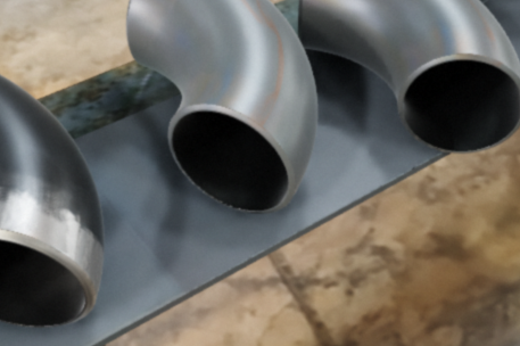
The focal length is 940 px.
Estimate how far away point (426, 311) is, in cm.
222.8
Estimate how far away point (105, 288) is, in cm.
71.3
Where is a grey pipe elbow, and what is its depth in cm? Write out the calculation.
Pixel: (180, 27)
Edge pixels: (182, 94), (302, 45)
Span in pixels = √((302 - 182)² + (94 - 45)²) = 130 px
Physical span ≈ 10.8 cm
Distance from the camera = focal length · physical span / span in pixels = 940 · 10.8 / 130 = 78.1 cm
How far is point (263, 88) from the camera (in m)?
0.713
